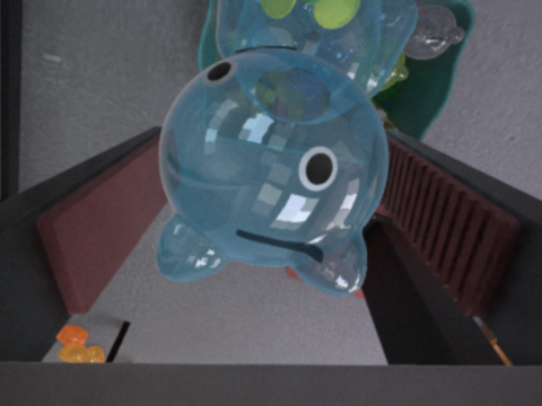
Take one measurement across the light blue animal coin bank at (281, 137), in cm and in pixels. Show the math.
Actual span ~ 6.5 cm
Edges: (166, 116), (388, 158)
Span in pixels = sqrt((388 - 166)**2 + (158 - 116)**2) = 226 px
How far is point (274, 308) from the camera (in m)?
1.16
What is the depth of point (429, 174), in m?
0.07
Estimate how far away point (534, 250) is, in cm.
4.7
